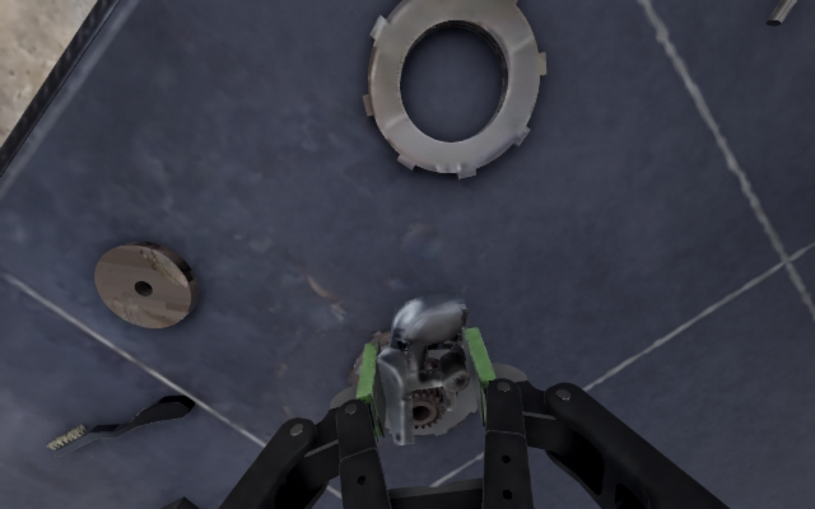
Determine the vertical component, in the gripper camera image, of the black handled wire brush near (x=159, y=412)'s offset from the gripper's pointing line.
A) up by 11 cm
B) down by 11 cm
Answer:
B
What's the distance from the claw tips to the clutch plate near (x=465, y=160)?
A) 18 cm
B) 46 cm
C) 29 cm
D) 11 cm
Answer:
D
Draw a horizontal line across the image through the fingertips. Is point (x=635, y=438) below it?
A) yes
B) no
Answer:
A
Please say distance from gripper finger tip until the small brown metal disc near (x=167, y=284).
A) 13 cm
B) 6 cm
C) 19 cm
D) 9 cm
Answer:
C
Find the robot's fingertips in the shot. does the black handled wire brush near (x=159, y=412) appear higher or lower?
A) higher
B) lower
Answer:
B
